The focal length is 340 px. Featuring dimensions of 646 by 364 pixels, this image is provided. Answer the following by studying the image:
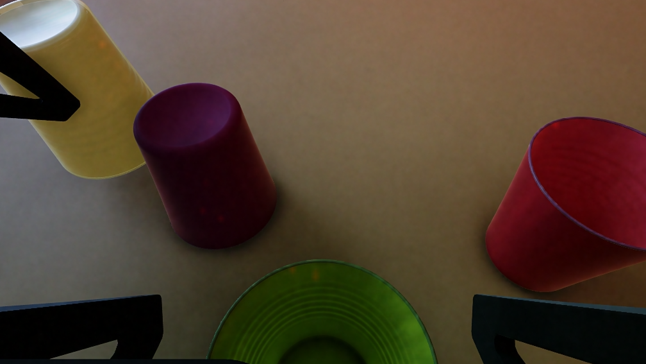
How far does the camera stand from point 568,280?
183 millimetres

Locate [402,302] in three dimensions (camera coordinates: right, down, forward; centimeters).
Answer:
(2.9, 4.4, 12.5)

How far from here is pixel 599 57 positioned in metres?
0.352

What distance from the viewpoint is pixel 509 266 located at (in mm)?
205

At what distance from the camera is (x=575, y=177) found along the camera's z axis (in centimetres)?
20.6

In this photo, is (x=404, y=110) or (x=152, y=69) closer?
(x=404, y=110)

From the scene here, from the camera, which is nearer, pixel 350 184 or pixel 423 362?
pixel 423 362

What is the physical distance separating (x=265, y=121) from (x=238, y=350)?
0.663 ft

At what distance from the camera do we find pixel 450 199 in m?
0.252

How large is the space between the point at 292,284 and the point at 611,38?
0.444 metres

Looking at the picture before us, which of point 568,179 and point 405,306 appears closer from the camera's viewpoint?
point 405,306

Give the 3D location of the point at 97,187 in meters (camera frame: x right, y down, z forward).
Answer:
(-0.167, 0.004, 0.257)

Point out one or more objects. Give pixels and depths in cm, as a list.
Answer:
- pink plastic cup (548, 234): 16.2 cm
- purple plastic cup (197, 138): 17.2 cm

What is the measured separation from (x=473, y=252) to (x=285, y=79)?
0.732 ft

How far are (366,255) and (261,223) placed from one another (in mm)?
73

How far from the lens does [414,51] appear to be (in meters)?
0.357

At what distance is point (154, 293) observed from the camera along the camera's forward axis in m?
0.212

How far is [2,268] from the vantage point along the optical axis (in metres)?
0.221
